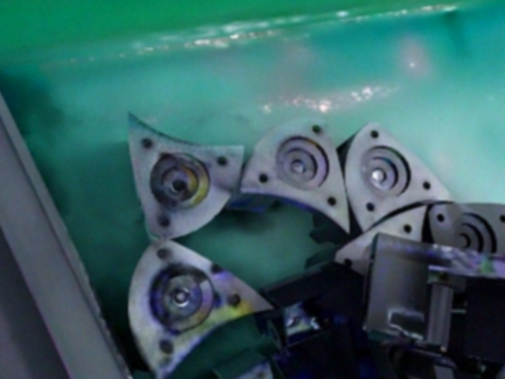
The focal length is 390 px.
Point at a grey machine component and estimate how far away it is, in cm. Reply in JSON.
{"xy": [269, 175], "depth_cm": 20.6}
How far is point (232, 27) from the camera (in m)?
0.27
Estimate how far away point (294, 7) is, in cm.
28.5
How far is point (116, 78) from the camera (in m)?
0.25
